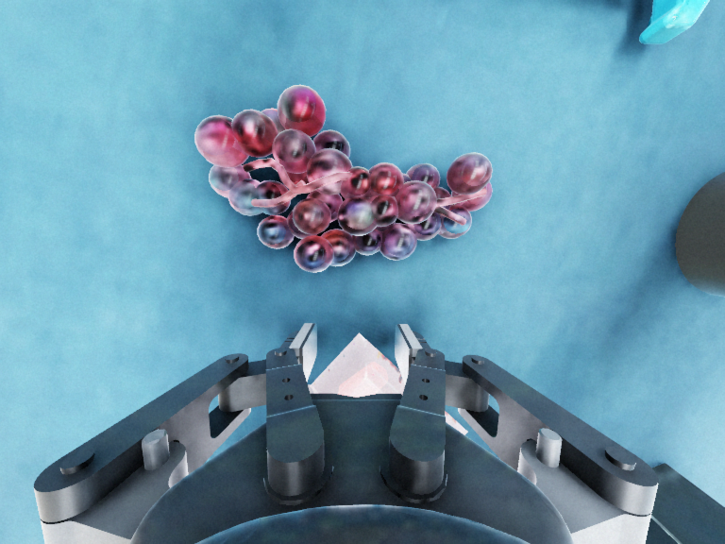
- the spot at pixel (721, 365) depth from viewpoint (inches): 6.7
- camera-to-spot at pixel (681, 128) distance (inches): 5.8
- true distance the spot at pixel (22, 362) to the spot at pixel (163, 37) (inches): 8.6
- the spot at pixel (312, 523) depth (inches): 0.9
- estimated depth of the spot at pixel (216, 12) (inches): 5.2
